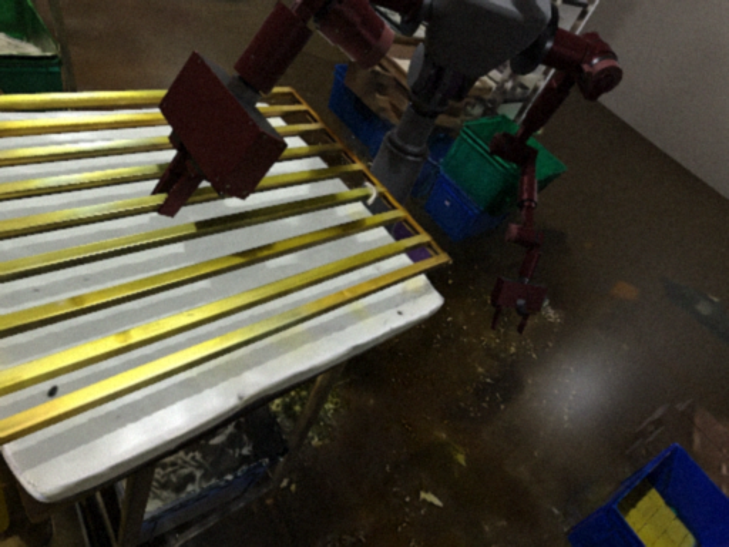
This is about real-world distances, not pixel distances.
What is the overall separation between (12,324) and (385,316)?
393 mm

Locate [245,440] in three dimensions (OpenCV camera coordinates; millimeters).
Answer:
(-298, 420, 1137)

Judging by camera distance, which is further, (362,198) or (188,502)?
(188,502)

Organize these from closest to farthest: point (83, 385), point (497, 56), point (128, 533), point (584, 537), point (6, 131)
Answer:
point (83, 385) < point (6, 131) < point (128, 533) < point (497, 56) < point (584, 537)

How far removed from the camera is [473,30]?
106.6cm

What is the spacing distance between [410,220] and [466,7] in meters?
0.625

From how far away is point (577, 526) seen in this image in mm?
1550

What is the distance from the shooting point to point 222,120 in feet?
1.606

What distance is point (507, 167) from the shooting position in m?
2.107

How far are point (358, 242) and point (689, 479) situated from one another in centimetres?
168.5

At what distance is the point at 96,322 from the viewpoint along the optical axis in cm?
46.0

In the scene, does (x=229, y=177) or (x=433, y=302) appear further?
(x=433, y=302)

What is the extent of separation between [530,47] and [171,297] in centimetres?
109.0

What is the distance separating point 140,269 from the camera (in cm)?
51.8

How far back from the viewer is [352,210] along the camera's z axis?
0.728 metres

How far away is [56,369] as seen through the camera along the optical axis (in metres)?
0.382

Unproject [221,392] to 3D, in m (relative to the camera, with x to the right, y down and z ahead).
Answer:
(-0.144, 0.120, 0.457)

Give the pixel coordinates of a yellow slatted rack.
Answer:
(127, 244)
